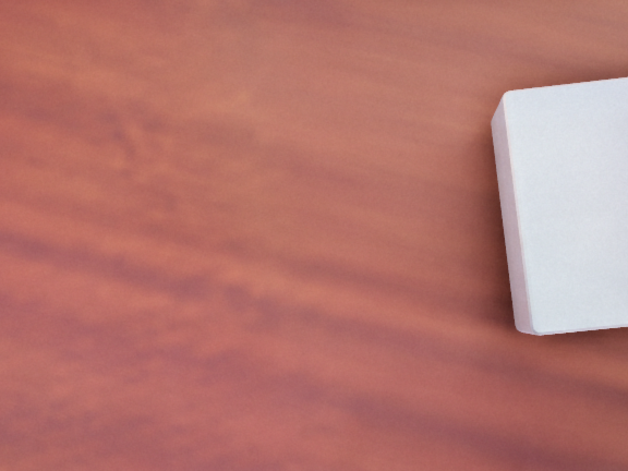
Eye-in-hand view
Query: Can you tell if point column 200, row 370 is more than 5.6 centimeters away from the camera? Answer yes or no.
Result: yes
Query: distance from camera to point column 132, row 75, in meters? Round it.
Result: In this image, the depth of point column 132, row 75 is roughly 0.12 meters.
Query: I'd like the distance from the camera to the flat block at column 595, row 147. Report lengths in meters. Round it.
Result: Along the camera's viewing axis, the flat block at column 595, row 147 is 0.10 meters out.
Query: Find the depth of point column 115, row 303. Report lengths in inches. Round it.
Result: Point column 115, row 303 lies at roughly 5 inches from the camera.
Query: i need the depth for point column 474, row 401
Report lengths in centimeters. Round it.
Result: Along the camera's viewing axis, point column 474, row 401 is 11 centimeters out.
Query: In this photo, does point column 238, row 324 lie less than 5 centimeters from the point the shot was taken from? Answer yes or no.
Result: no
